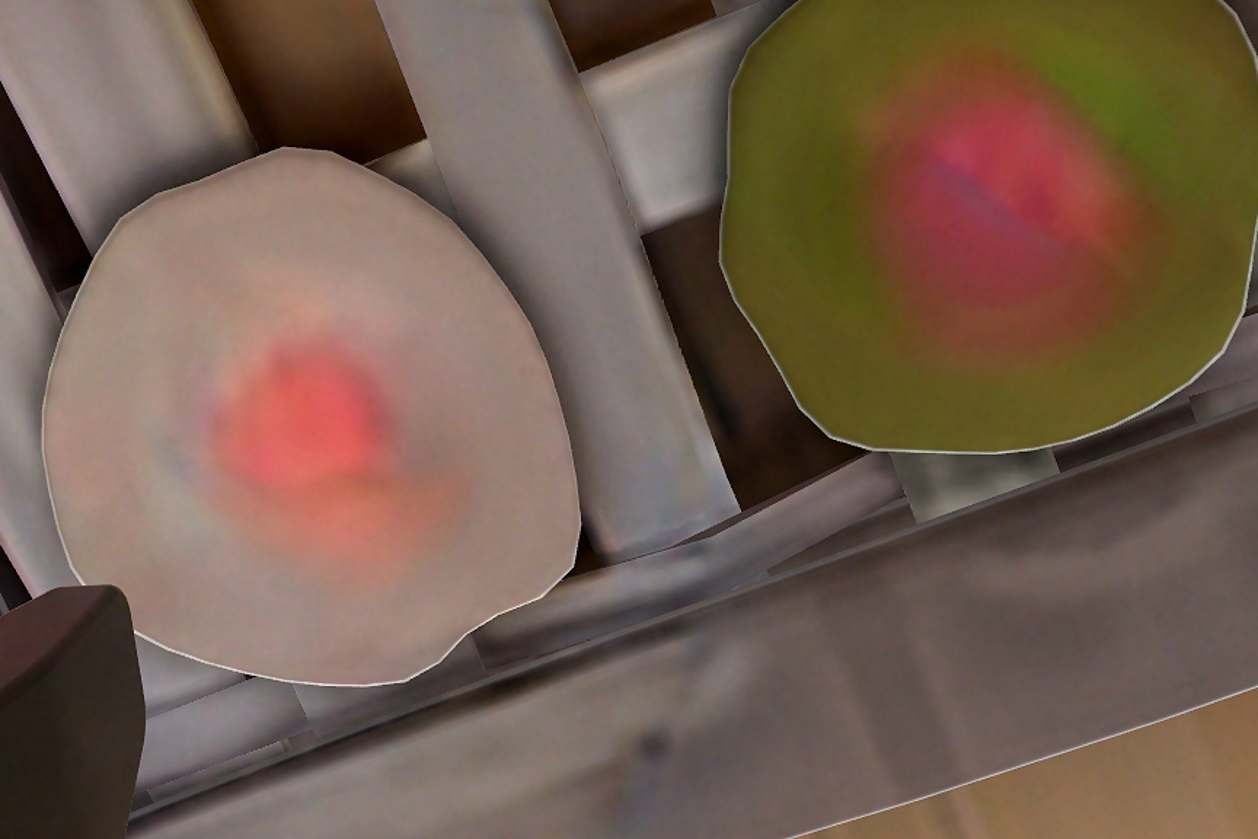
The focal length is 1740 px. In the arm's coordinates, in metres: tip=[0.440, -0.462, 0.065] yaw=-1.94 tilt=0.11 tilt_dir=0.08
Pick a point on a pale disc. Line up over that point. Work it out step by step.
Pale disc: pixel (318, 407)
Spot straight below the gripper: (693, 276)
Offset right in the picture ≈ -0.045 m
Offset up in the picture ≈ -0.010 m
Picture right, in the arm's axes = (cos(yaw), sin(yaw)) = (cos(-1.94), sin(-1.94)) = (-0.361, -0.933)
Picture up, in the arm's axes = (-sin(yaw), cos(yaw)) = (0.933, -0.361)
Move = offset right × picture right + offset up × picture up = -0.045 × (-0.361, -0.933) + (-0.010) × (0.933, -0.361) = (0.007, 0.046) m
New position = tip + move = (0.440, -0.462) + (0.007, 0.046) = (0.447, -0.416) m
Distance to move = √(0.007² + 0.046²) = 0.047 m
Lined up before the move (within 0.02 m)? 0.047 ≥ 0.02, so no
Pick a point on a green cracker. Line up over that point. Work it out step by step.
Green cracker: pixel (885, 287)
Spot straight below the gripper: (693, 276)
Offset right in the picture ≈ 0.022 m
Offset up in the picture ≈ 0.002 m
Picture right, in the arm's axes = (cos(yaw), sin(yaw)) = (cos(-1.94), sin(-1.94)) = (-0.361, -0.933)
Picture up, in the arm's axes = (-sin(yaw), cos(yaw)) = (0.933, -0.361)
Move = offset right × picture right + offset up × picture up = 0.022 × (-0.361, -0.933) + 0.002 × (0.933, -0.361) = (-0.006, -0.021) m
New position = tip + move = (0.440, -0.462) + (-0.006, -0.021) = (0.434, -0.483) m
Distance to move = √((-0.006)² + (-0.021)²) = 0.022 m
Lined up before the move (within 0.02 m)? 0.022 ≥ 0.02, so no
